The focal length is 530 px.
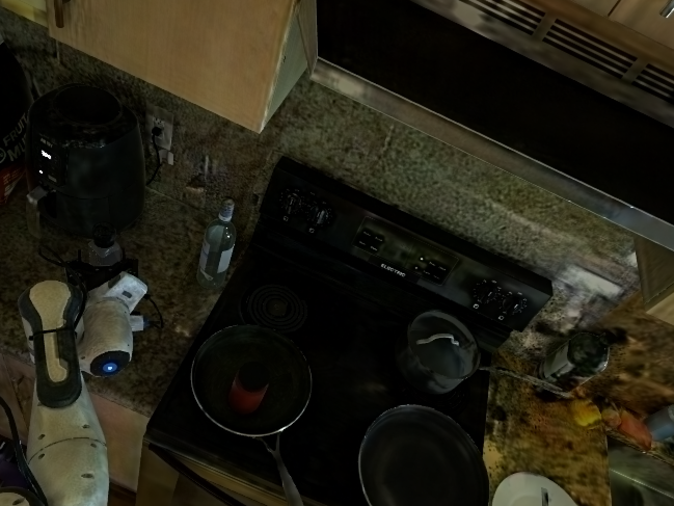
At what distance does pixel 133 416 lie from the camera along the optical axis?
1.290 m

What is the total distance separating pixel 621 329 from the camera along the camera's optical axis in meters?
1.420

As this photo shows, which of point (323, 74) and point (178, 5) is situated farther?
point (178, 5)

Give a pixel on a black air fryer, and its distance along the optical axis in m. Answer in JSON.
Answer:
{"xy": [66, 154], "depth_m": 1.165}

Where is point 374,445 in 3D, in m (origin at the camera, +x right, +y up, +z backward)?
(0.086, -0.445, -1.206)

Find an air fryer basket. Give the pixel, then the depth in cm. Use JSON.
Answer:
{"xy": [76, 215], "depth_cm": 128.5}

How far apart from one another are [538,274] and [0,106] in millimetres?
1390

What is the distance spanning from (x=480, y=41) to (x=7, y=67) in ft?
3.873

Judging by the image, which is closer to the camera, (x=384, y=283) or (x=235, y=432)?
(x=235, y=432)

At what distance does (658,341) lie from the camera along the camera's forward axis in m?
1.409

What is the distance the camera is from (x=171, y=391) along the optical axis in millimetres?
1141

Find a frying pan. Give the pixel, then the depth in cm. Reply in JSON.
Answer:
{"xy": [245, 339], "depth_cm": 126.8}

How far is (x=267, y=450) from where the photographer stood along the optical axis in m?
1.133

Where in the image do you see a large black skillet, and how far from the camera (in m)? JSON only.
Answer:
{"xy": [442, 484], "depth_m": 1.199}

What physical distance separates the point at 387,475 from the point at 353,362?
0.948 feet

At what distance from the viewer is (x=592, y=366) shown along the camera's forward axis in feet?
4.608

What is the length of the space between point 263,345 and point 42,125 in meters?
0.699

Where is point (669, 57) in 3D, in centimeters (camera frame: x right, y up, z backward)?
(41.9, 24.6, -68.0)

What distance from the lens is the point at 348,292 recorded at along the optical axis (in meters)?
1.480

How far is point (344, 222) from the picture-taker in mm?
1320

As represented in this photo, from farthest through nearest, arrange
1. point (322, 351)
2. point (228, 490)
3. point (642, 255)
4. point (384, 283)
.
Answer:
point (384, 283) > point (322, 351) > point (228, 490) > point (642, 255)
